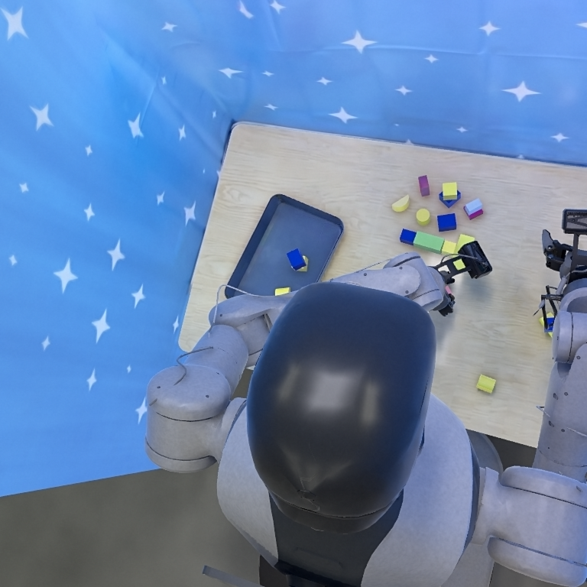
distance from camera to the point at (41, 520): 229 cm
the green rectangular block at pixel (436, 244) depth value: 136 cm
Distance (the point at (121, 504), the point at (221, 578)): 160 cm
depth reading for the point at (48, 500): 230 cm
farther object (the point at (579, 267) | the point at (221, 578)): the point at (579, 267)
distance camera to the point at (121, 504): 223 cm
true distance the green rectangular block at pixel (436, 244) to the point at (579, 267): 38 cm
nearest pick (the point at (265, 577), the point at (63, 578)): the point at (265, 577)
